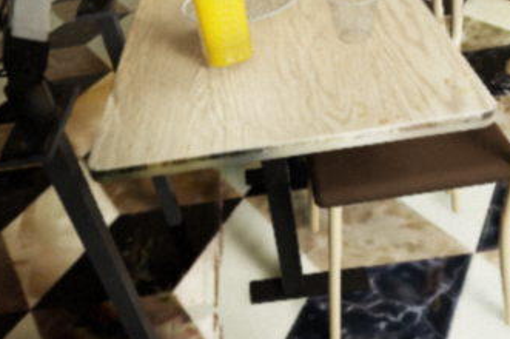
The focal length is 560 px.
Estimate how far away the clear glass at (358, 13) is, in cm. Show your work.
Physical size ≈ 7.3 cm
Edge pixels: (331, 13), (375, 13)
Apparent size = 375 - 331 = 44 px
Distance from the camera = focal length * physical size / apparent size = 560 * 7.3 / 44 = 92.9 cm
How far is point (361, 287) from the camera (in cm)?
146.3
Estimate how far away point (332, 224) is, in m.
1.12
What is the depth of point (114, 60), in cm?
140.8
